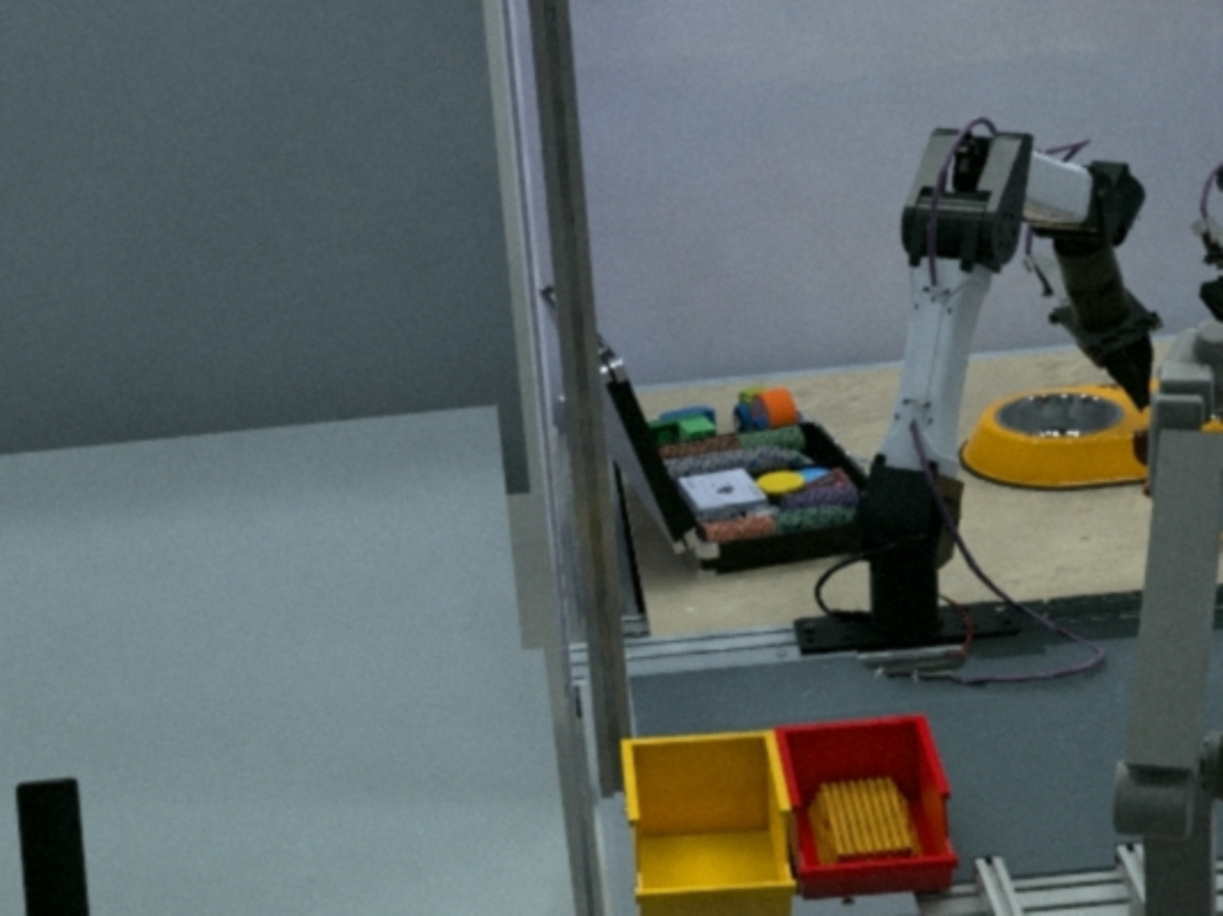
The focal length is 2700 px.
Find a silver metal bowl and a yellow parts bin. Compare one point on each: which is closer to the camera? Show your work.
Silver metal bowl: at (1031, 421), depth ≈ 290.6 cm
Yellow parts bin: at (691, 818), depth ≈ 213.6 cm
Comparison: 213.6 < 290.6
Answer: yellow parts bin
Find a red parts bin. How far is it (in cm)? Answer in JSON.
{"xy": [916, 772], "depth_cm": 215.4}
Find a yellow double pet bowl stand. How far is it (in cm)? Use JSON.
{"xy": [1035, 471], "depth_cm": 278.3}
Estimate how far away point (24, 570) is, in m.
2.842
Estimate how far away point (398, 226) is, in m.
3.154
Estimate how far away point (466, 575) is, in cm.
271.5
